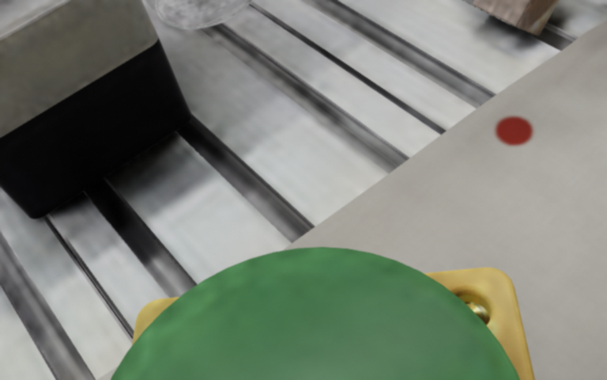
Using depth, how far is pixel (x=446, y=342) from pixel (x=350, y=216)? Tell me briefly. A straight line from pixel (x=446, y=342) to pixel (x=350, y=216) would be 12.0 centimeters long.
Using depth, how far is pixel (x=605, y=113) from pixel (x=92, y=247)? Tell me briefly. A straight line from pixel (x=605, y=113) to pixel (x=92, y=247) would be 17.4 centimeters long.
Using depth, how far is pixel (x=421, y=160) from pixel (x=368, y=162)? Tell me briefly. A straight line from pixel (x=421, y=160) to pixel (x=368, y=162) would be 1.9 centimeters long.
